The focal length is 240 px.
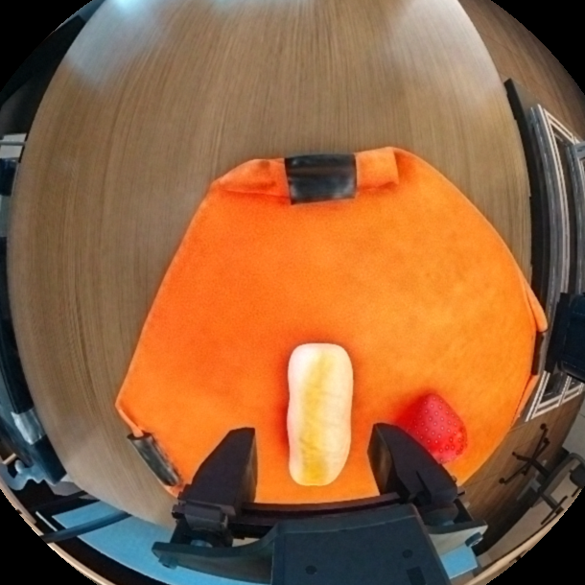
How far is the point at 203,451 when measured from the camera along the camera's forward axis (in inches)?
5.08

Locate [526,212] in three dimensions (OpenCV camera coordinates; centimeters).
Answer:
(17.2, -5.8, 11.2)

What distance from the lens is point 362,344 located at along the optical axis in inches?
4.68

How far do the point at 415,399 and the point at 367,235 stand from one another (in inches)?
3.95

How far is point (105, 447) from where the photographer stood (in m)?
0.136

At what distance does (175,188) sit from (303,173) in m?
0.069

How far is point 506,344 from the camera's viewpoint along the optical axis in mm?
120

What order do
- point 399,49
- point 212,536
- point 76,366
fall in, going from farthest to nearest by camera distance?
point 76,366 → point 399,49 → point 212,536

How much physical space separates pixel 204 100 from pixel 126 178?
66 mm

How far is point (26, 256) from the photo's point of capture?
0.115 metres

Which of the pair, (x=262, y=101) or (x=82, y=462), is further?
(x=82, y=462)

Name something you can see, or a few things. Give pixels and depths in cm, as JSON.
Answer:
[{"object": "elongated cream-colored food", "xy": [321, 416], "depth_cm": 10.1}]

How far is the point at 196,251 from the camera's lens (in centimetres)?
11.3

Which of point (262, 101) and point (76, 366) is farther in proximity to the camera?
point (76, 366)

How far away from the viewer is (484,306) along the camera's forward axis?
0.117 metres

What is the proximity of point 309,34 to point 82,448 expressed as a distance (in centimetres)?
39.5

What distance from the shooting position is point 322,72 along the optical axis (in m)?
0.102

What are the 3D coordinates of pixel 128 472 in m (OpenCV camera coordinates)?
(-0.146, 0.161, 0.140)
